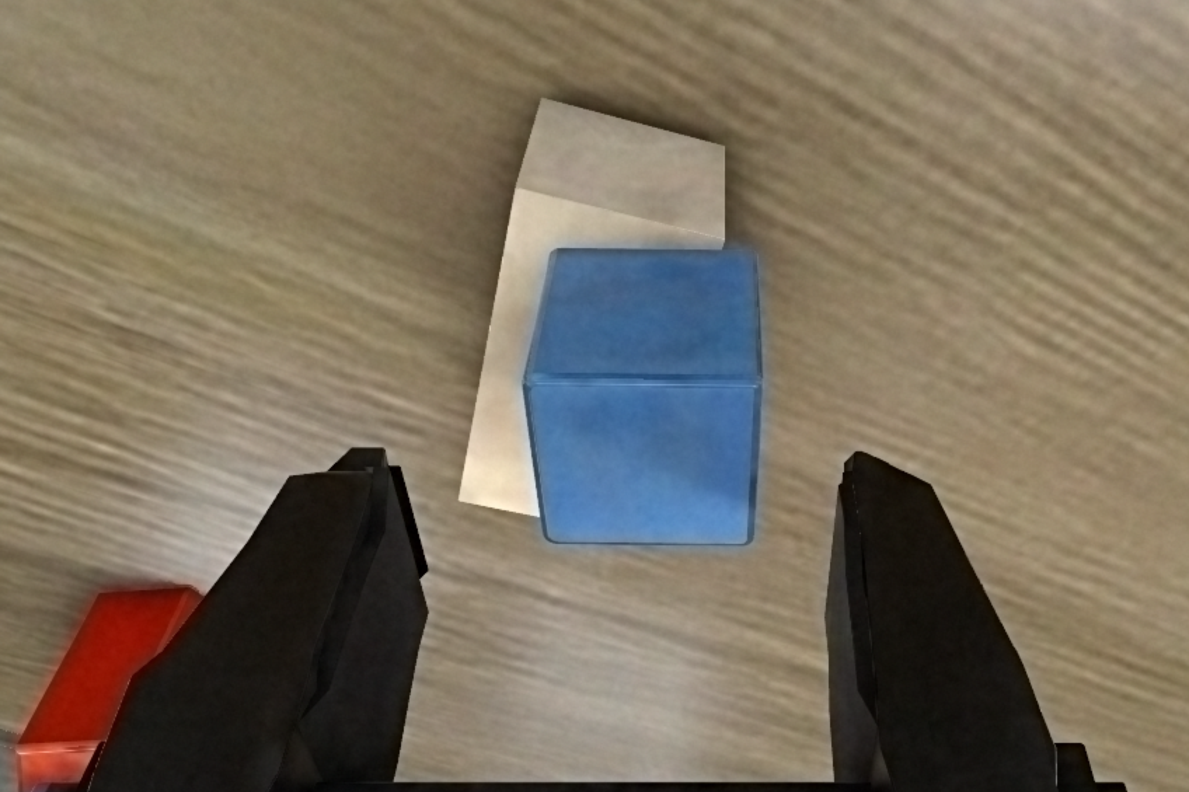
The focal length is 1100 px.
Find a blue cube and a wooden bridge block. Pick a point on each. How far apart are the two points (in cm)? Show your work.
Blue cube: at (635, 381), depth ≈ 13.2 cm
Wooden bridge block: at (628, 161), depth ≈ 16.1 cm
Difference in the image plane ≈ 3.5 cm
Depth difference = 16.1 - 13.2 = 2.9 cm
Total distance = √(difference in the image plane² + depth difference²) = √(3.5² + 2.9²) = 4.5 cm
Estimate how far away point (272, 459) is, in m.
0.221
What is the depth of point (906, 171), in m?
0.178
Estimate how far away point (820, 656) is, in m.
0.264
